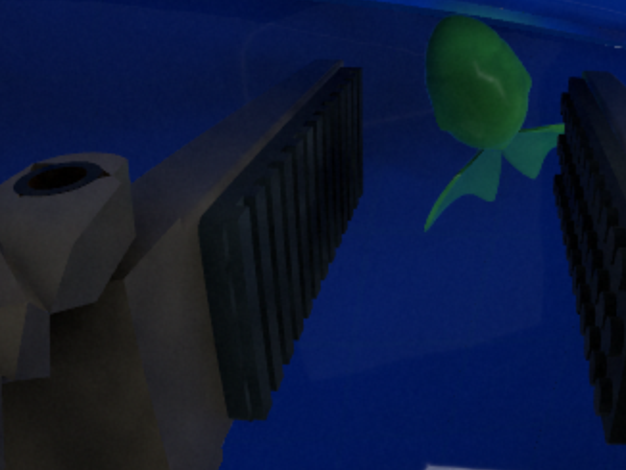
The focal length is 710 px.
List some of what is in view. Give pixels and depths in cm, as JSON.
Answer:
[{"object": "green toy fish", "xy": [486, 68], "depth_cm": 10.6}]

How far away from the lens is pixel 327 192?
0.082m

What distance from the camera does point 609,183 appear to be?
5.9 cm

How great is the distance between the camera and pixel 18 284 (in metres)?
0.032

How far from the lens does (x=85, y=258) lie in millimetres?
37

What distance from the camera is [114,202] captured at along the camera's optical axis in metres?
0.041

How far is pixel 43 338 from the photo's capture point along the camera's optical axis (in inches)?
1.23

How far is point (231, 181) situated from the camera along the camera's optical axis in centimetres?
5.9

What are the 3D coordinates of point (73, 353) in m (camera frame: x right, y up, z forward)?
(-0.015, -0.007, 0.044)

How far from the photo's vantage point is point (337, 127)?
8.5 cm
